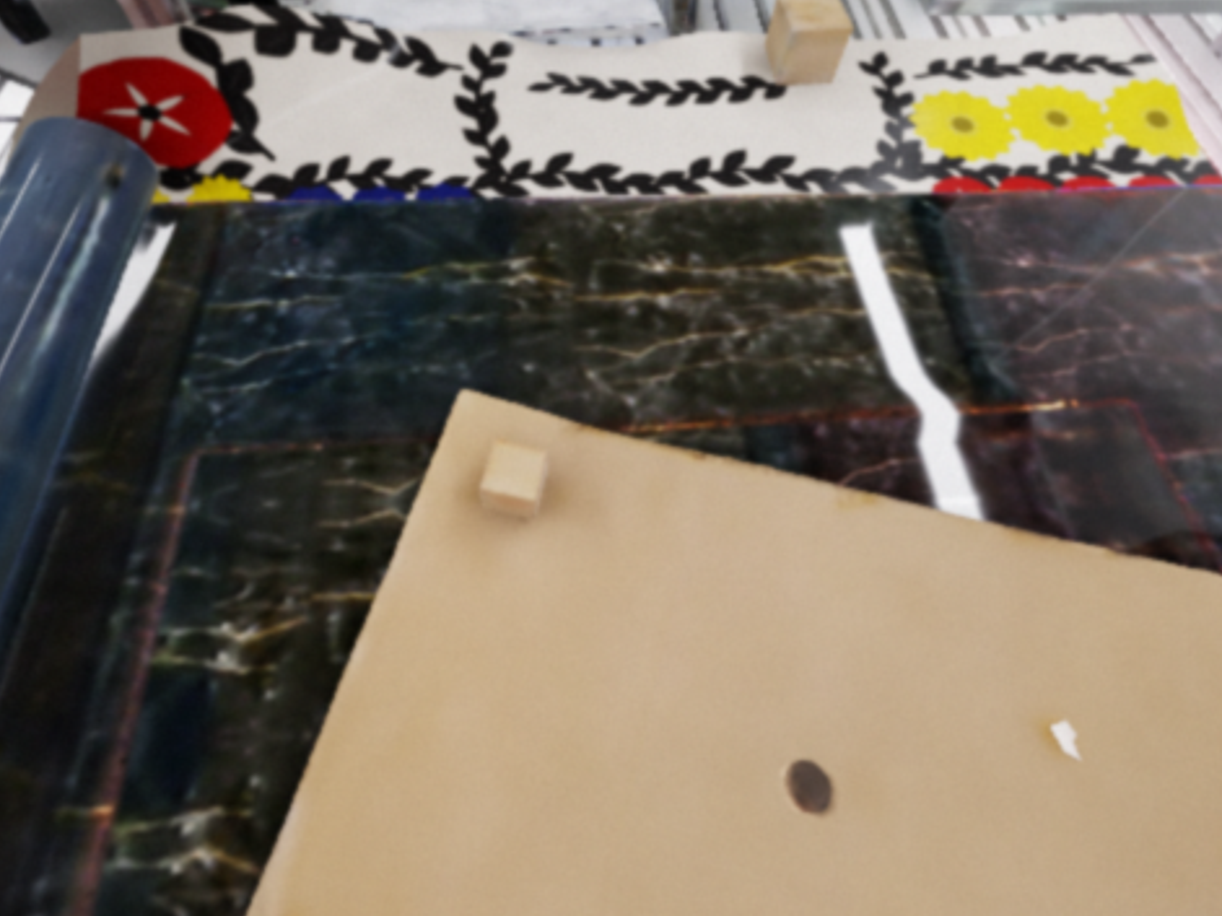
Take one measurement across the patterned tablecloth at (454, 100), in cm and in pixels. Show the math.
Real size ≈ 89.3 cm
Edges: (25, 105), (1177, 93)
Size in pixels = sqrt((1177 - 25)^2 + (105 - 93)^2) = 1152 px
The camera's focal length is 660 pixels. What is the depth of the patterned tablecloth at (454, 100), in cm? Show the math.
Depth = focal length * real size / size in pixels = 660 * 89.3 / 1152 = 51.2 cm
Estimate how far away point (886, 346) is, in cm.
43.2
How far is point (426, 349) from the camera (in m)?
0.432
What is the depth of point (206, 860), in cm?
29.8
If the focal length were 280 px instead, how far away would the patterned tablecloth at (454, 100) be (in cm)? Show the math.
Depth = focal length * real size / size in pixels = 280 * 89.3 / 1152 = 21.7 cm
